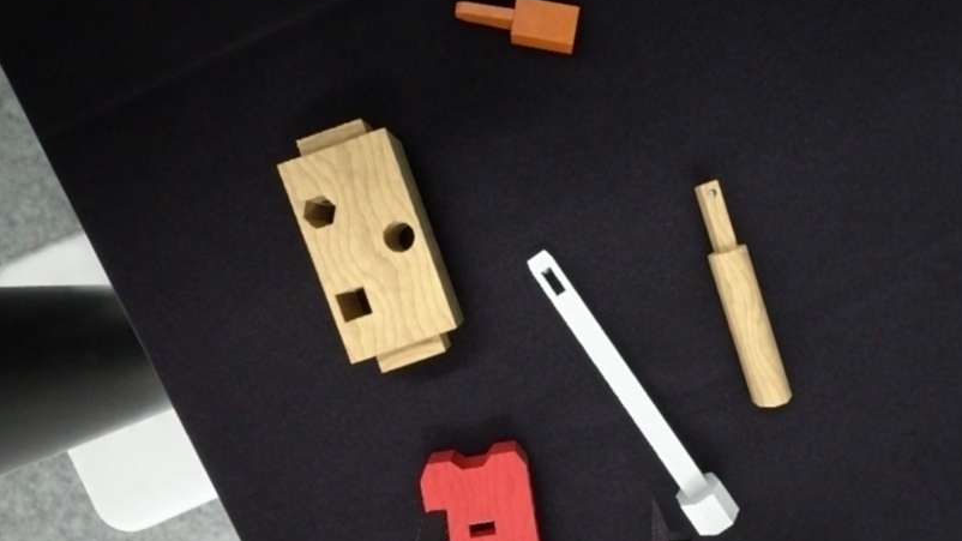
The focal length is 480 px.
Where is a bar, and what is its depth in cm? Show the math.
Position in the image: (715, 514)
Endpoints: (536, 255), (724, 528)
Span in the image = √((724 − 536)² + (528 − 255)²) = 331 px
Actual span ≈ 18.2 cm
Depth = focal length × actual span / span in the image = 480 × 18.2 / 331 = 26.4 cm
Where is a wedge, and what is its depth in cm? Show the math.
Position in the image: (537, 25)
Endpoints: (456, 9), (575, 30)
Span in the image = √((575 − 456)² + (30 − 9)²) = 121 px
Actual span ≈ 6.6 cm
Depth = focal length × actual span / span in the image = 480 × 6.6 / 121 = 26.2 cm
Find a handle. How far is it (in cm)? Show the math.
Position in the image: (761, 385)
Endpoints: (706, 183), (774, 406)
Span in the image = √((774 − 706)² + (406 − 183)²) = 233 px
Actual span ≈ 12.9 cm
Depth = focal length × actual span / span in the image = 480 × 12.9 / 233 = 26.6 cm
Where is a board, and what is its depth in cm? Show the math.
Position in the image: (365, 199)
Endpoints: (330, 129), (413, 362)
Span in the image = √((413 − 330)² + (362 − 129)²) = 247 px
Actual span ≈ 12.9 cm
Depth = focal length × actual span / span in the image = 480 × 12.9 / 247 = 25.1 cm
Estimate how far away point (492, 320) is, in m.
0.278
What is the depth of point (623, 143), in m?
0.272
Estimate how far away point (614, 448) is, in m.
0.284
